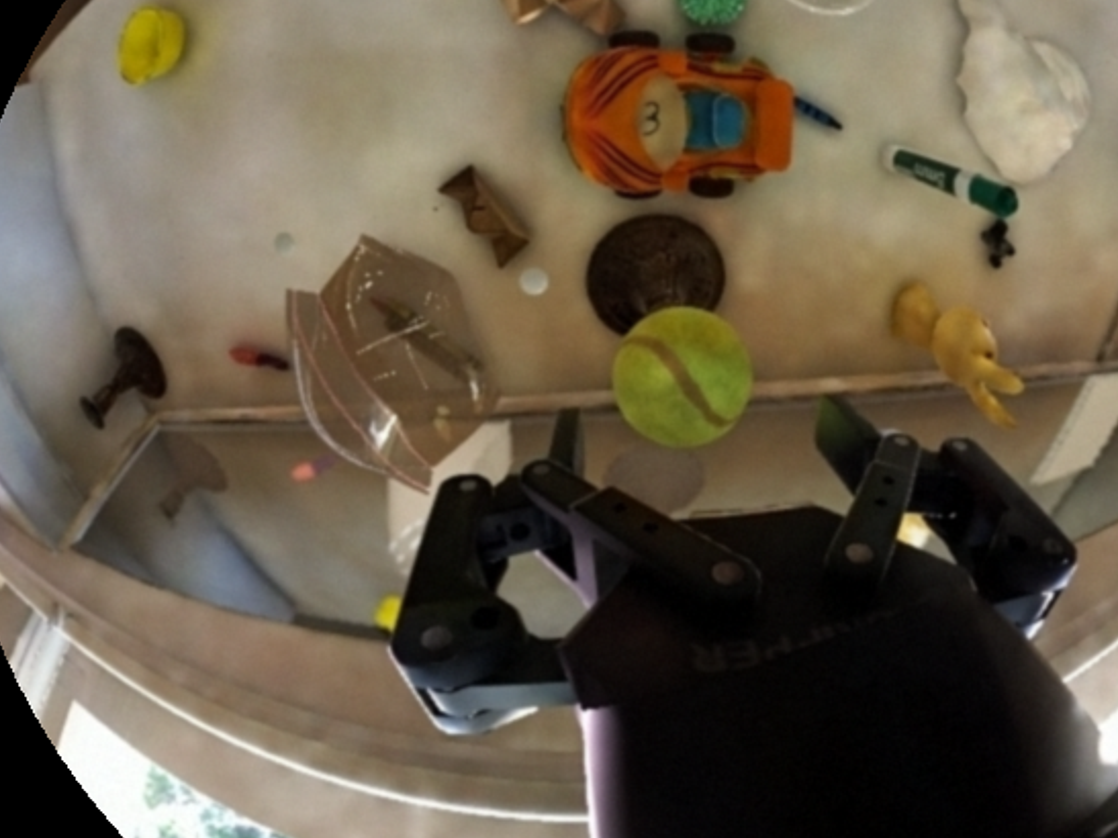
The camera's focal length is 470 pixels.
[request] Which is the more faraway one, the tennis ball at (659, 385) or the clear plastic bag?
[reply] the clear plastic bag
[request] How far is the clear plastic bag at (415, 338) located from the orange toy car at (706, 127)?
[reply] 7.8 inches
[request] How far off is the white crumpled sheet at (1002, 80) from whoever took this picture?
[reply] 7.1 inches
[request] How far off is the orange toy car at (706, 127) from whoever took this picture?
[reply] 8.3 inches
